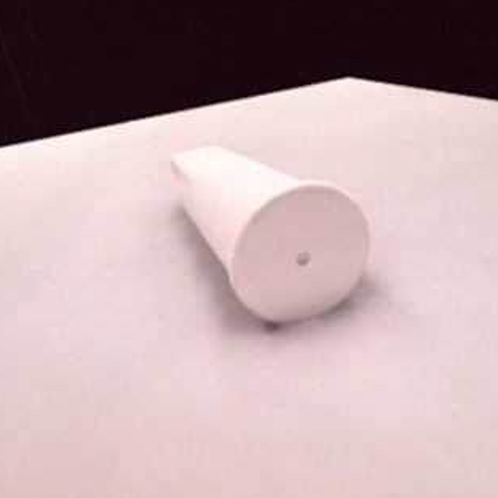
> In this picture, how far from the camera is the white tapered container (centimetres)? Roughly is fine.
7 cm
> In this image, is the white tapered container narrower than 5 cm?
yes
